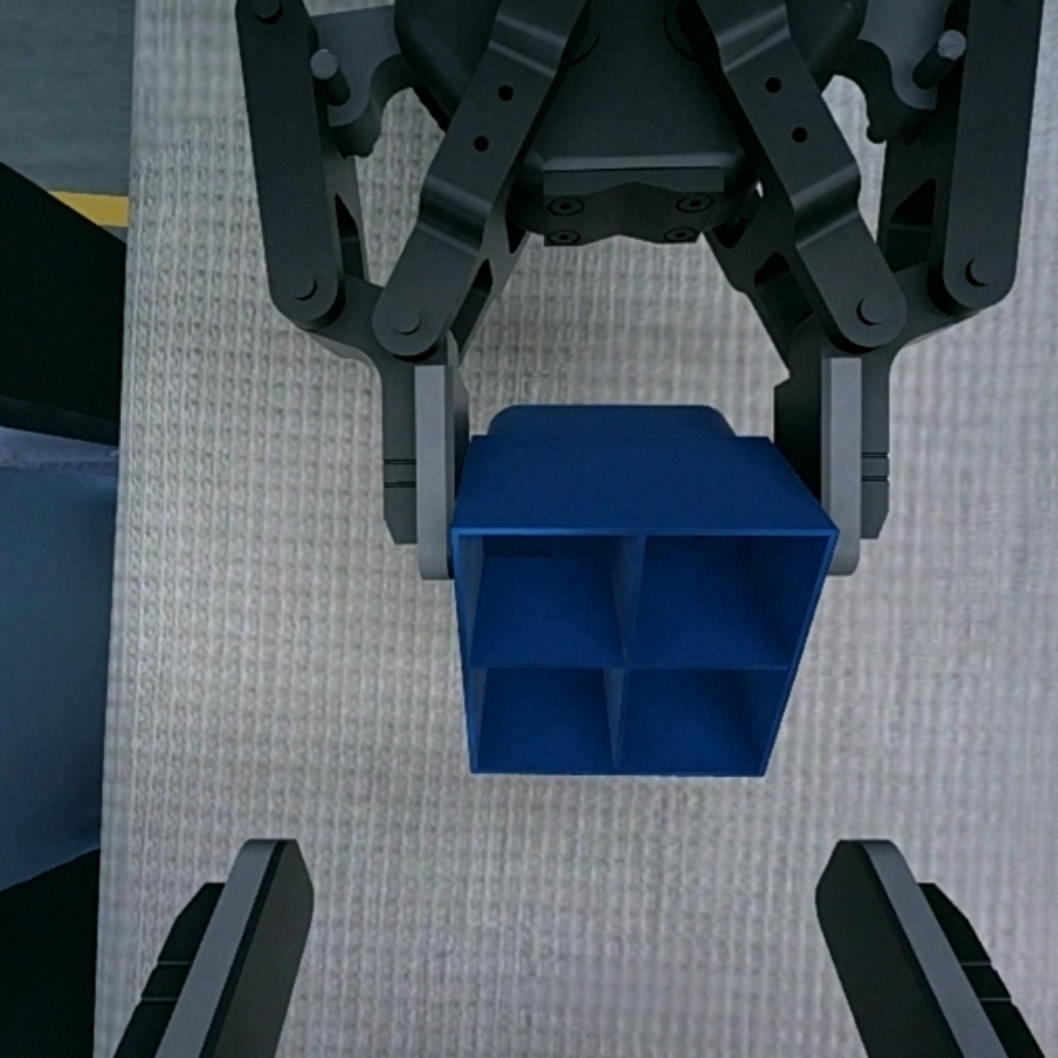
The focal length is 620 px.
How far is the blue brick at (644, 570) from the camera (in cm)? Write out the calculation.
Actual size: about 8.2 cm
Edges: (644, 405), (644, 775)
Size in pixels = 775 - 405 = 370 px
Depth = focal length * actual size / size in pixels = 620 * 8.2 / 370 = 13.7 cm
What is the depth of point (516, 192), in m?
0.11
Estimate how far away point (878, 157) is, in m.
0.28
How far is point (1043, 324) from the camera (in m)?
0.27
